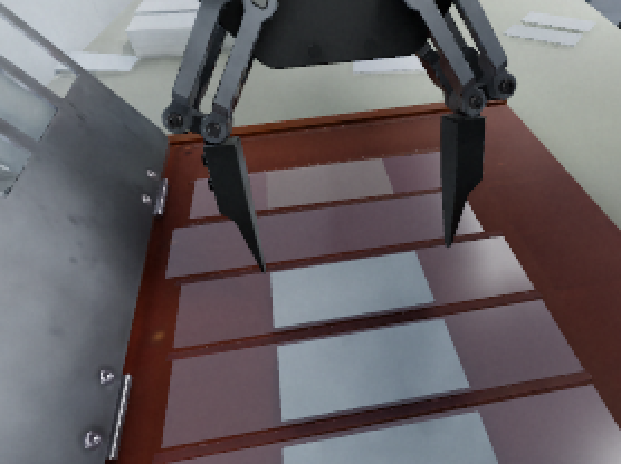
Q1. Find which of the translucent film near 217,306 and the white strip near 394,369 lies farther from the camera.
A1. The translucent film, I'd say.

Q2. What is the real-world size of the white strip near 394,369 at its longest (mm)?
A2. around 76 millimetres

